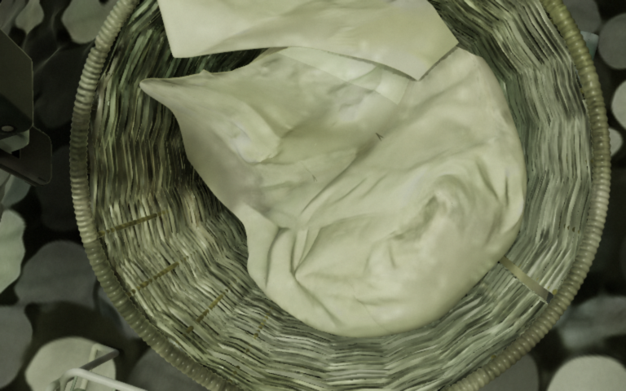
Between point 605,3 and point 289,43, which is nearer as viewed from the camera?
point 289,43

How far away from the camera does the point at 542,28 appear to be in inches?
16.55

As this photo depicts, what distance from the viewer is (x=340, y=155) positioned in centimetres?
52.1

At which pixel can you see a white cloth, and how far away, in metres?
(358,128), 0.509 metres

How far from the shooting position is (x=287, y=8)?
1.360 ft

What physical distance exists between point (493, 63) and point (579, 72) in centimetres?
12.0

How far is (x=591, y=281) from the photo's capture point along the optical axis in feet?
2.176

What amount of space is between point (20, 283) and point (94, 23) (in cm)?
24.0

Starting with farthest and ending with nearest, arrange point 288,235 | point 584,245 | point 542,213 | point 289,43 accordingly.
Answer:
point 288,235, point 542,213, point 289,43, point 584,245

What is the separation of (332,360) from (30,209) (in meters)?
0.369

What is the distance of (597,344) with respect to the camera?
26.37 inches

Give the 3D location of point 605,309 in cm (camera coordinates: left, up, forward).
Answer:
(-23.8, -9.3, 65.8)

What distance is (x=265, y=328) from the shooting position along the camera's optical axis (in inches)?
19.94

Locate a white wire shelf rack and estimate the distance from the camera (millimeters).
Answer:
[92, 376], 539 millimeters

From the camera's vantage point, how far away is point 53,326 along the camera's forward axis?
27.74 inches

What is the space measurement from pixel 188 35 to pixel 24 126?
0.511ft

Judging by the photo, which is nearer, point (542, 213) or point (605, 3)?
point (542, 213)

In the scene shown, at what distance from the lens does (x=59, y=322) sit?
2.316ft

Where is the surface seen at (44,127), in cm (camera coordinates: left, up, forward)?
(24.2, 6.1, 73.0)
